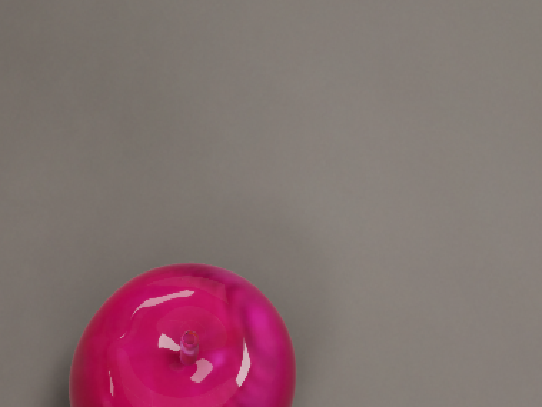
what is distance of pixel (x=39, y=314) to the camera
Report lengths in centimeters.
42.0
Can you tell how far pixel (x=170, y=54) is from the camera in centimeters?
48.4
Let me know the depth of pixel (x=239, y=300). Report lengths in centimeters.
36.0
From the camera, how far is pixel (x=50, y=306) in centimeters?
42.2
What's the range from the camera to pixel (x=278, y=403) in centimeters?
35.4
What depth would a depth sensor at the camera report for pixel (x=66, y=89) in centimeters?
46.9
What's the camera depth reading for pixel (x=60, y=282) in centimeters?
42.7
